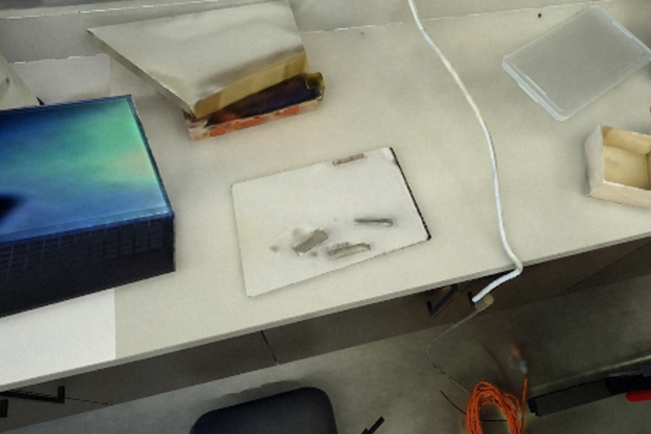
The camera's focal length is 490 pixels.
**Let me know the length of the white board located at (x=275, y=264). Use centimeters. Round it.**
32 cm

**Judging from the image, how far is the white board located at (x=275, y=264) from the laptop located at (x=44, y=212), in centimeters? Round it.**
36 cm

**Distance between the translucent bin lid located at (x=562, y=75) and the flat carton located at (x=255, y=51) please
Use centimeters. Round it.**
66 cm

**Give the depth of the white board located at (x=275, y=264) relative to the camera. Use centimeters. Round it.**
81 cm

